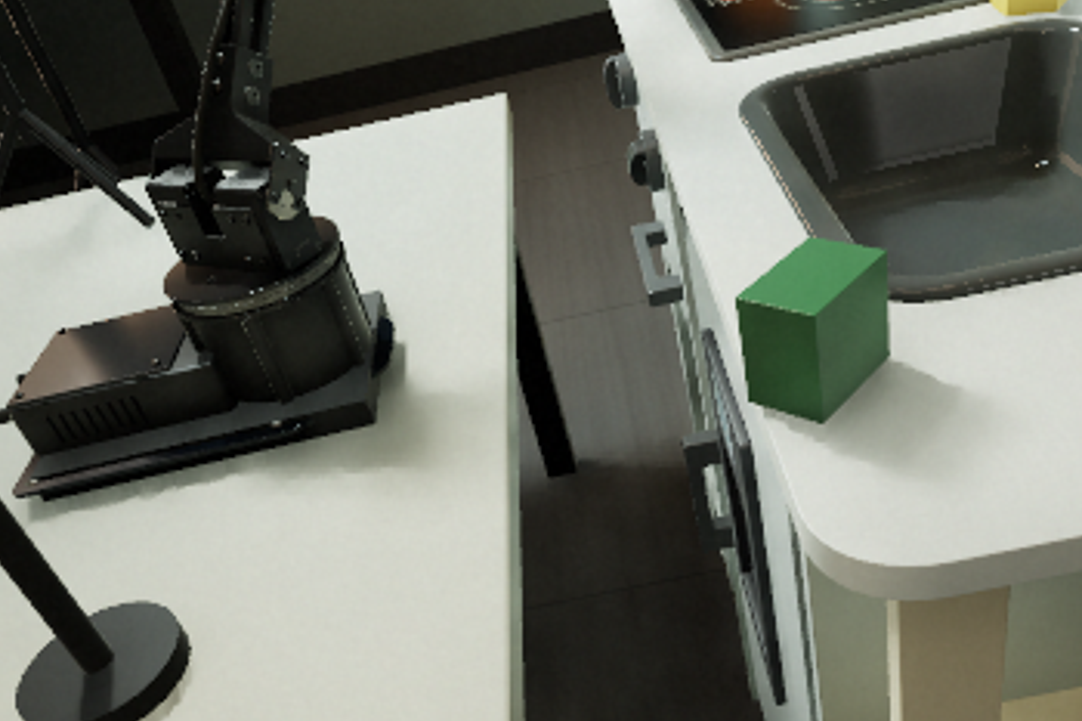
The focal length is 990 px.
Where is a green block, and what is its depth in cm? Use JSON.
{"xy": [830, 348], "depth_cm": 27.4}
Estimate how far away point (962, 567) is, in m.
0.235
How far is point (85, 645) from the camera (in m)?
0.411
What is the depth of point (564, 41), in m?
2.579
